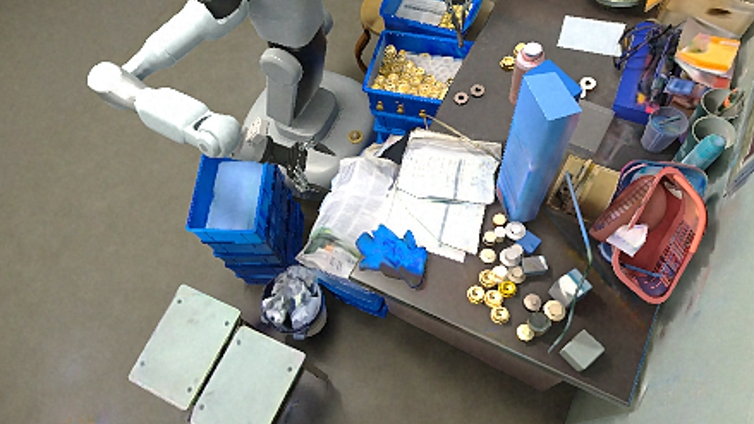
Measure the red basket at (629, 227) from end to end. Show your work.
Real size ≈ 22.8 cm
Edge pixels: (616, 276), (694, 189)
Apparent size = √((694 − 616)² + (276 − 189)²) = 117 px
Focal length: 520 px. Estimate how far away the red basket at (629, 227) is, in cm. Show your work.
Depth = focal length × real size ÷ apparent size = 520 × 22.8 ÷ 117 = 101.3 cm
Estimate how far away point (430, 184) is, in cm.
142.7
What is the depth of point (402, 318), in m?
2.005
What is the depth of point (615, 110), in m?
1.413
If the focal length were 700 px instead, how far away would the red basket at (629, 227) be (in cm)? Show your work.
Depth = focal length × real size ÷ apparent size = 700 × 22.8 ÷ 117 = 136.4 cm
